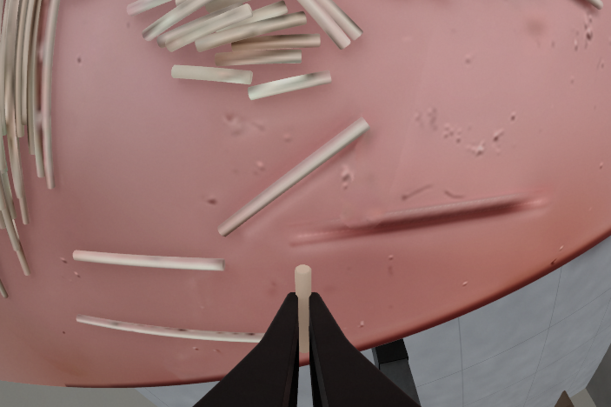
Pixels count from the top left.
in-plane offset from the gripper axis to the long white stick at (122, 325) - left by 11.1 centimetres, down by 6.2 centimetres
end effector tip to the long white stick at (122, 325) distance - 13.1 centimetres
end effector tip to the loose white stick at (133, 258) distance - 9.0 centimetres
